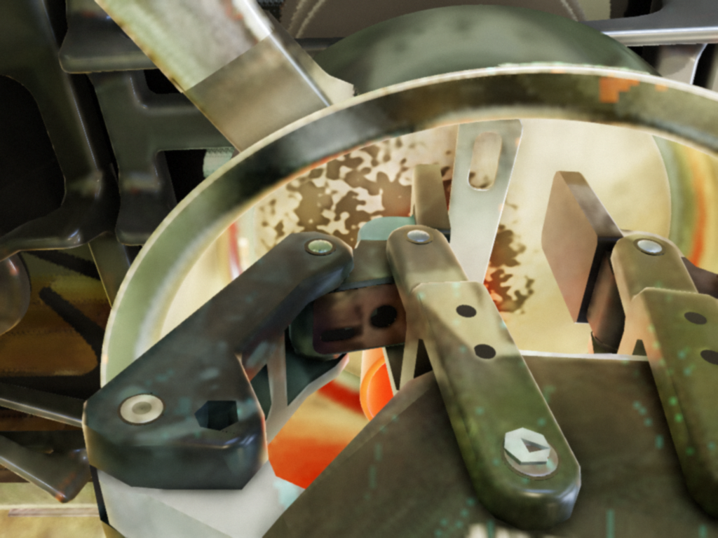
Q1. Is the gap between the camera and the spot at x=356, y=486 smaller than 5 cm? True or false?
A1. false

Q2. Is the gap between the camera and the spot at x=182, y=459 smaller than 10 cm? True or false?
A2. true

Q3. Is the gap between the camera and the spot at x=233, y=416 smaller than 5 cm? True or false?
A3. false

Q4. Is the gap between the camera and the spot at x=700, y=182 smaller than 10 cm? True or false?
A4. false

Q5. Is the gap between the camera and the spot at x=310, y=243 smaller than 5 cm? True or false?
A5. false

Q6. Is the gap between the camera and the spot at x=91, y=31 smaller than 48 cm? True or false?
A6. true

